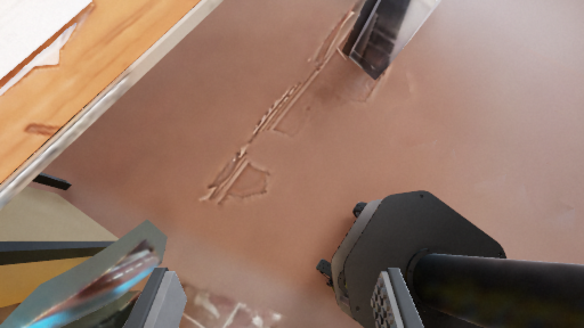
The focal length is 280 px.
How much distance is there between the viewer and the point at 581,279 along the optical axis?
43.0 cm

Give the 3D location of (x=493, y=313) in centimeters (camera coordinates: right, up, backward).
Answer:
(40.1, -29.9, -55.5)

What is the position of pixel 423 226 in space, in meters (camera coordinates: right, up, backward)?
(0.420, -0.198, -0.889)

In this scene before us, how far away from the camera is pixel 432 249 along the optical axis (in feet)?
2.820

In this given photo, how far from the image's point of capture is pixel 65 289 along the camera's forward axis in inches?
21.74

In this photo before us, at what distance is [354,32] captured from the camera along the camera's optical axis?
4.435 feet

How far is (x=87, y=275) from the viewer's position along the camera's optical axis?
616mm

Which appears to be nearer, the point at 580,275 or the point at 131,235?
the point at 580,275

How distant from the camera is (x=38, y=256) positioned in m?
0.576

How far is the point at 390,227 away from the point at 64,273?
0.825m

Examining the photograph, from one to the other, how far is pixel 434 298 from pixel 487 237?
0.334 metres

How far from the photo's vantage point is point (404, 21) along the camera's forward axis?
113.8 cm

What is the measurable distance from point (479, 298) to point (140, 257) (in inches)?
33.61

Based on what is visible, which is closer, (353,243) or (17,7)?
(17,7)

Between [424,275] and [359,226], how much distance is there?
27.3 cm

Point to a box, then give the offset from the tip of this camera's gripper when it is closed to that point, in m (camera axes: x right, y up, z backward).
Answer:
(378, 38), offset (0.404, 0.621, -1.173)

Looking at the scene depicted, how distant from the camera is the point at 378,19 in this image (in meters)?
1.222

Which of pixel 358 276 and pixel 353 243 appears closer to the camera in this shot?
pixel 358 276
